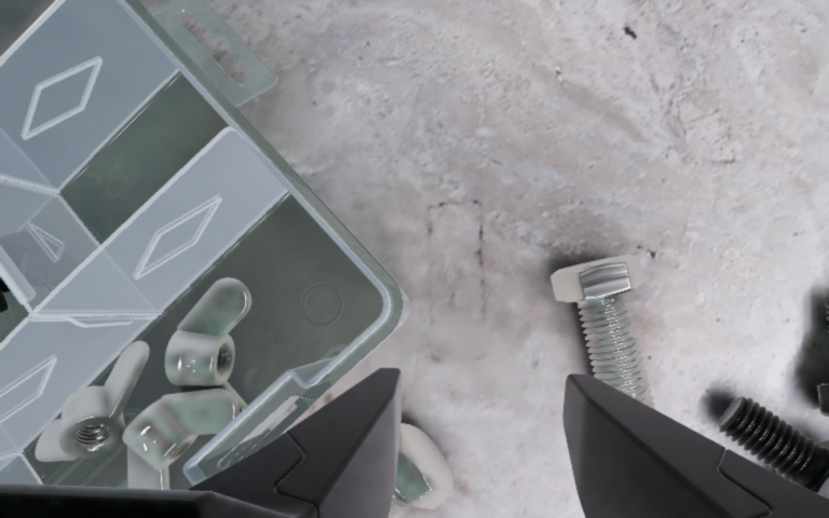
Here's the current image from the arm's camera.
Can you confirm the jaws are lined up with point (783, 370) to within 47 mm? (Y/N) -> N
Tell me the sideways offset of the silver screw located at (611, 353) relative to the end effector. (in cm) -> right 4.3 cm
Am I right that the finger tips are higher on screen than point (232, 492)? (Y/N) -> Y
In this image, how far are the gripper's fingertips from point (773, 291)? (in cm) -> approx. 12.3 cm
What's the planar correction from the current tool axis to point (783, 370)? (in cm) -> right 9.8 cm and down 2.6 cm
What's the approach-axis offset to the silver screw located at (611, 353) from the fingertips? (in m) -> approx. 0.059 m
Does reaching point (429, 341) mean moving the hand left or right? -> left
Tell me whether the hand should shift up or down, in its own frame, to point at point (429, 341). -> down
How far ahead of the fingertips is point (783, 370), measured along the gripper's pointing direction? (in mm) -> approx. 67 mm
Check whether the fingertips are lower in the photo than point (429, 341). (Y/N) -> Y
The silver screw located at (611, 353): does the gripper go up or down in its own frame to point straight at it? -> down
